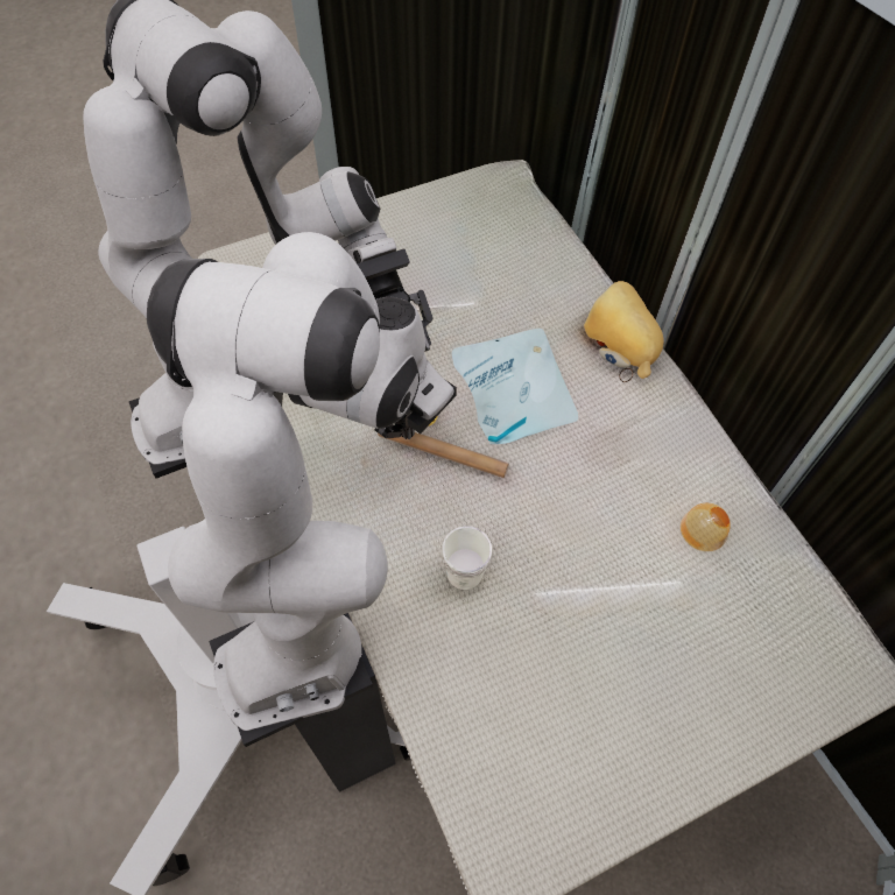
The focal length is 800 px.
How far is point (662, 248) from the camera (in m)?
1.603
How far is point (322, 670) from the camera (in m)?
1.132
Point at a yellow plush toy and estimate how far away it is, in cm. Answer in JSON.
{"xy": [620, 326], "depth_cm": 149.0}
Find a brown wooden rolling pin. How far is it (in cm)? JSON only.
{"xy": [459, 455], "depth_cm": 140.9}
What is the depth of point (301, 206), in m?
1.289
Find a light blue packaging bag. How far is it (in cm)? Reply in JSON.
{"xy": [526, 374], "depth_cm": 151.5}
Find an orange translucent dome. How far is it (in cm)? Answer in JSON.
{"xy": [714, 526], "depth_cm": 131.2}
